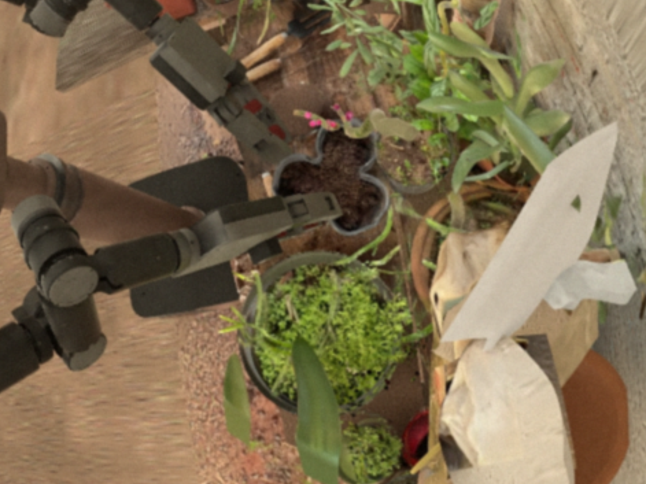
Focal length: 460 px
Give the depth of the striped leaf plant at (428, 7) relative to the camera.
(a) 37.9 centimetres
(b) 56.4 centimetres
(c) 83.9 centimetres
(b) 56.4 centimetres
what depth is the large pot at (316, 300) at
(a) 351.4 centimetres
(b) 160.7 centimetres
(c) 73.5 centimetres
(c) 73.5 centimetres
How much distance lies between pixel (233, 237) and the large pot at (316, 300), point to point?
(a) 39.6 centimetres
(b) 27.8 centimetres
(b) 27.8 centimetres
Pick the nearer of pixel (425, 84) and pixel (578, 203).
(a) pixel (425, 84)
(b) pixel (578, 203)
(b) pixel (578, 203)
Pixel (376, 289) vs pixel (233, 237): is the first one farther from the camera?
(a) No
(b) Yes
(b) Yes
